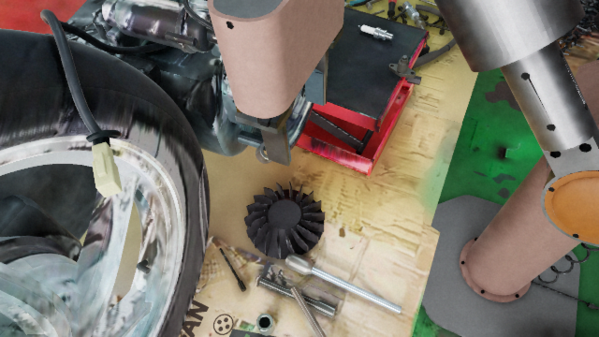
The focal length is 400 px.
1. What depth would a depth sensor at the camera report for the black cable at pixel (112, 185) in meters? Answer in JSON.
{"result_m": 0.242}
2. Range to the cam chain tensioner at pixel (401, 68) in meters? Answer in JSON.
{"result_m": 0.610}
3. Which one is farther, camera-wise: the cooling fan at pixel (283, 217) or the surface at (224, 37)? Answer in JSON.
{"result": "cooling fan at pixel (283, 217)"}
4. Which of the surface at (156, 60) and the surface at (138, 253) is at the front, depth-wise? Answer in JSON.
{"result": "surface at (156, 60)"}
5. What's the distance from my viewpoint to the short socket at pixel (265, 329) in meters? Answer in JSON.
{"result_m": 0.528}
6. Is it the surface at (374, 69) or the surface at (186, 19) that's farther from the camera? Answer in JSON.
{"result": "surface at (374, 69)"}
7. The surface at (46, 145) is how far from the camera in meters? Answer in JSON.
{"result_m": 0.276}
8. Let me check the distance from the surface at (46, 145) to the black cable at pixel (112, 185). Measure in meters. Answer in JSON.
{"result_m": 0.075}
